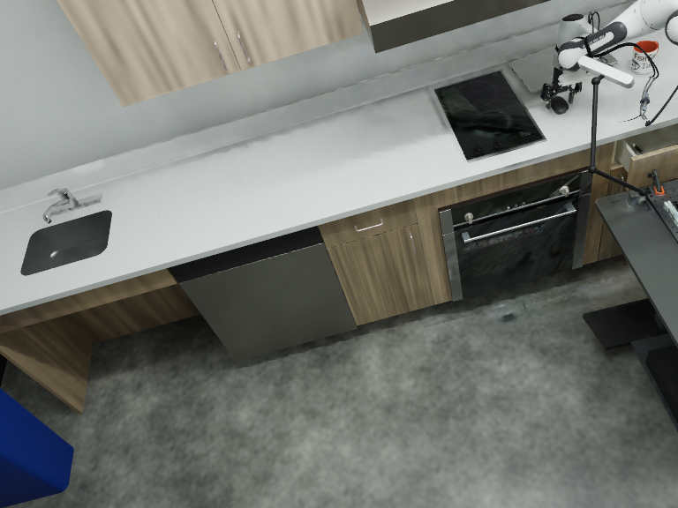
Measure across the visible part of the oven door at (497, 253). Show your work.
Physical size ≈ 59.9 cm
Edge pixels: (446, 267), (586, 229)
Size in pixels = √((586 − 446)² + (267 − 229)²) = 145 px
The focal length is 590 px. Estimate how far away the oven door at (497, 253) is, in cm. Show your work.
Distance from the camera = focal length × physical size / size in pixels = 590 × 59.9 / 145 = 243.7 cm
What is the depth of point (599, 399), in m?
2.391
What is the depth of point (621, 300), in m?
2.650
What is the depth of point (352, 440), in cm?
252.8
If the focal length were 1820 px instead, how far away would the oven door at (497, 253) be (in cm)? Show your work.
Distance from the camera = focal length × physical size / size in pixels = 1820 × 59.9 / 145 = 751.8 cm
